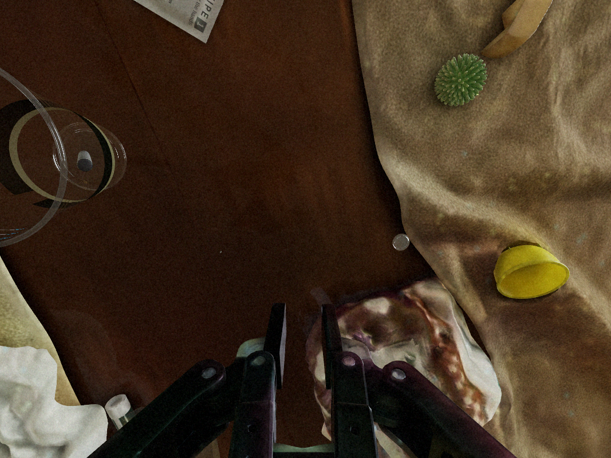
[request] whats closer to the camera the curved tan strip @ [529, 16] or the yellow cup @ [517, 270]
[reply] curved tan strip
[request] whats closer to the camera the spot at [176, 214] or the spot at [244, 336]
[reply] spot at [176, 214]
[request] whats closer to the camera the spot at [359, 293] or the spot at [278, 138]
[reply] spot at [278, 138]
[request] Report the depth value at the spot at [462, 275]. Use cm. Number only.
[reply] 28.8
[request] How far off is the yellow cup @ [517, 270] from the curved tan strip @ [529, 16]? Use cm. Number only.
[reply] 24.0
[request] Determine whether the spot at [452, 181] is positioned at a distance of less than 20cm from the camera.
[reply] no
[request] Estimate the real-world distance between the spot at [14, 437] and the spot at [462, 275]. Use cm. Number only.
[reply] 43.3
